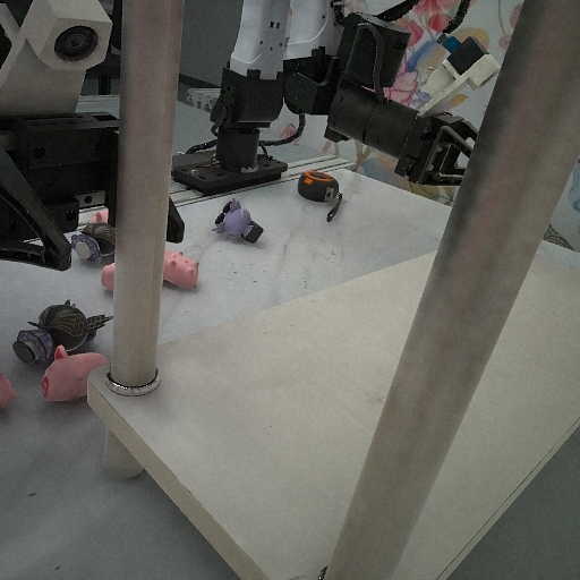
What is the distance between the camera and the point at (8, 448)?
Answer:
33.1 cm
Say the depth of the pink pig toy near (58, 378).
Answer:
35.7 cm
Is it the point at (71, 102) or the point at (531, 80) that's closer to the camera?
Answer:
The point at (531, 80)
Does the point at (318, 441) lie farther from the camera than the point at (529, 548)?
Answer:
No
